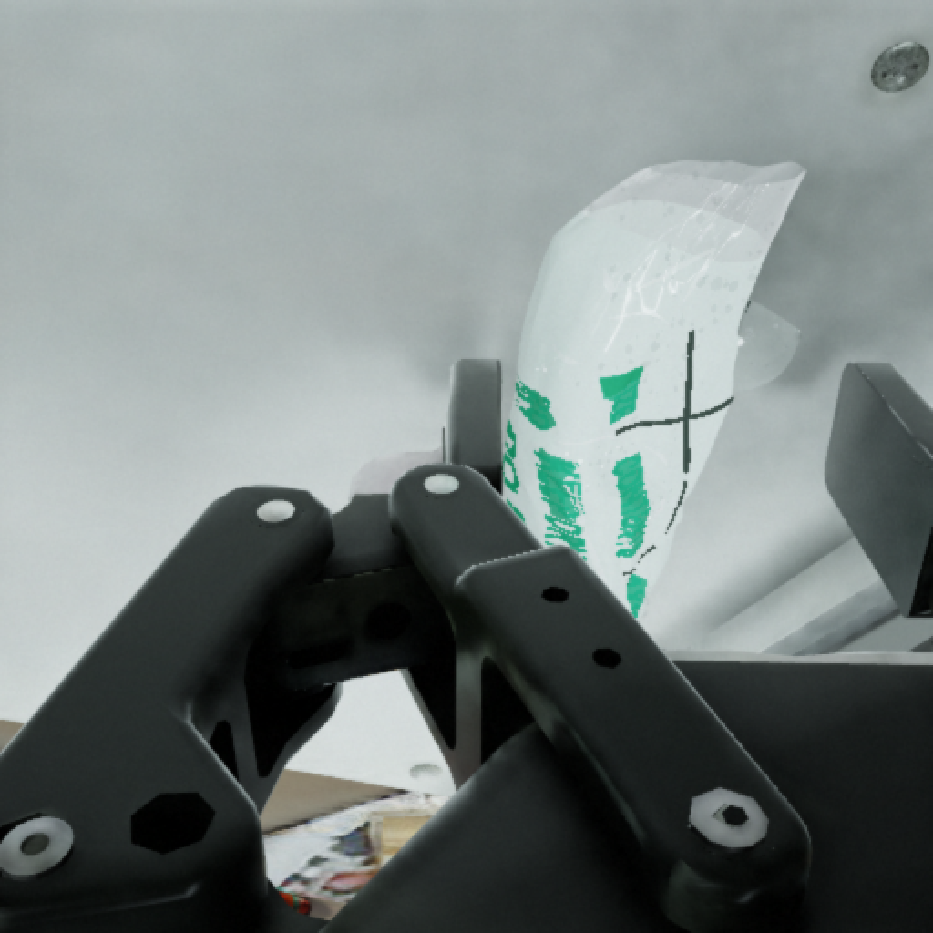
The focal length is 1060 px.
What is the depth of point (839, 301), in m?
0.169
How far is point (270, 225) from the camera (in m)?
0.156
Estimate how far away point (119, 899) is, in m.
0.072
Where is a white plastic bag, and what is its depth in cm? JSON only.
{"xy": [624, 327], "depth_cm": 14.3}
